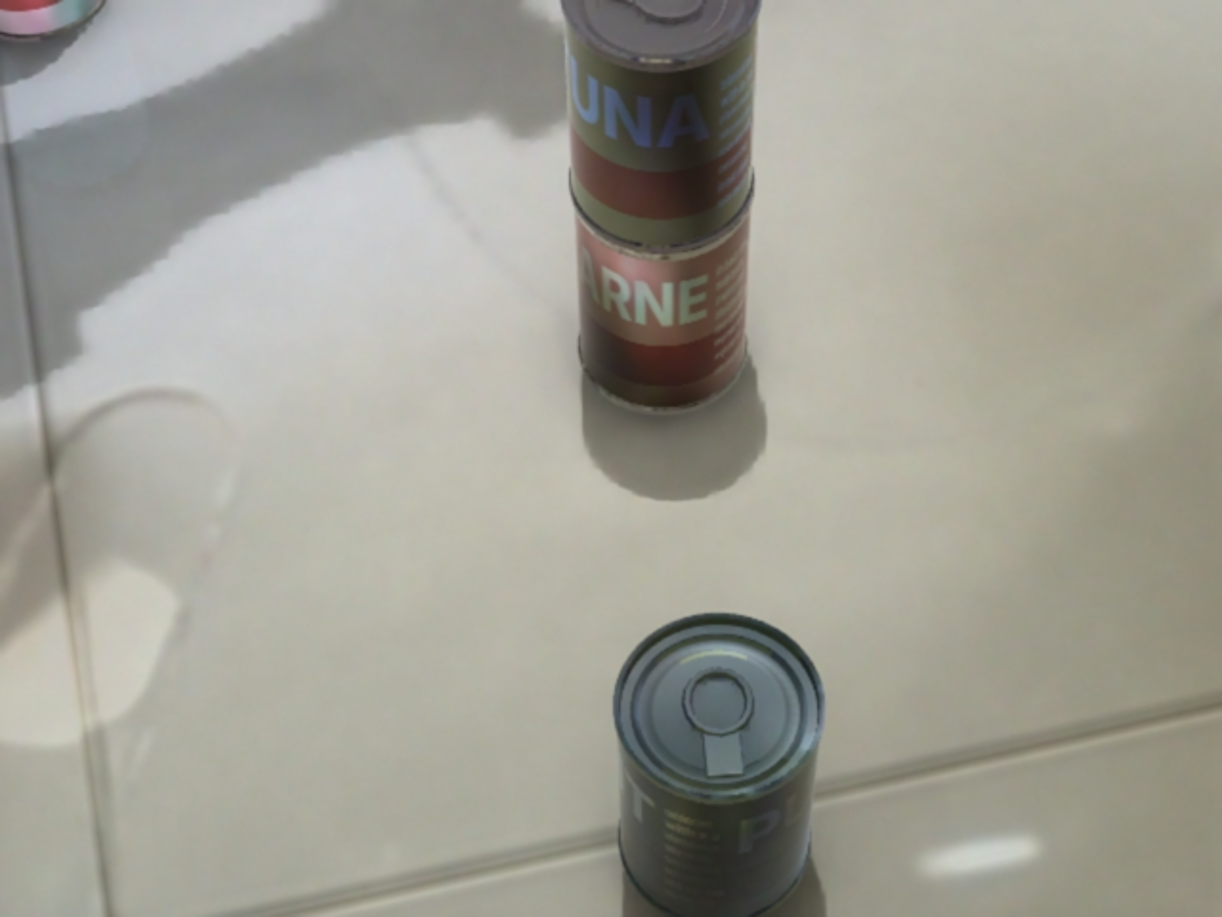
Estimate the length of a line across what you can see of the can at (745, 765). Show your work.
Real span: about 5.0 cm
Opposite edges: (618, 765), (816, 765)
Span in pixels = 816 - 618 = 198 px
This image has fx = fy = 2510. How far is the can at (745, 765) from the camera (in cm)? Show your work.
Distance from the camera = focal length * real span / span in pixels = 2510 * 5.0 / 198 = 63.4 cm
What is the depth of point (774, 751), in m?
0.63
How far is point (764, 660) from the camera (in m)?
0.64
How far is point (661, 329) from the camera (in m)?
0.74
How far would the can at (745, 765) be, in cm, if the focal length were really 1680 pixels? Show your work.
Distance from the camera = focal length * real span / span in pixels = 1680 * 5.0 / 198 = 42.4 cm
